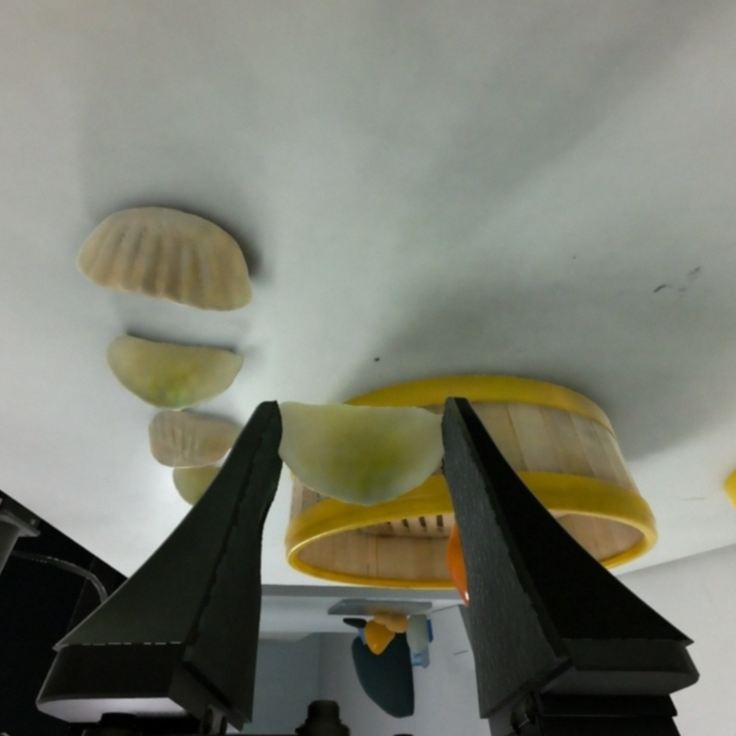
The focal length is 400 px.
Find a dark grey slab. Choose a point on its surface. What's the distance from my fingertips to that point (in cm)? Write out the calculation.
Where the fingertips would meet: at (362, 424), depth ≈ 12.9 cm
Dark grey slab: at (367, 608), depth ≈ 104.6 cm
Ahead = object depth - fingertip depth = 104.6 - 12.9 = 91.7 cm
Right of the fingertips ≈ 3.5 cm
Down from the fingertips ≈ 69.4 cm
Distance = √(ahead² + right² + down²) = √(91.7² + 3.5² + 69.4²) = 115.1 cm
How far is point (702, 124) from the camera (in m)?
0.113
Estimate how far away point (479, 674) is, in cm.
9.4
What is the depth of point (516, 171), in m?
0.123
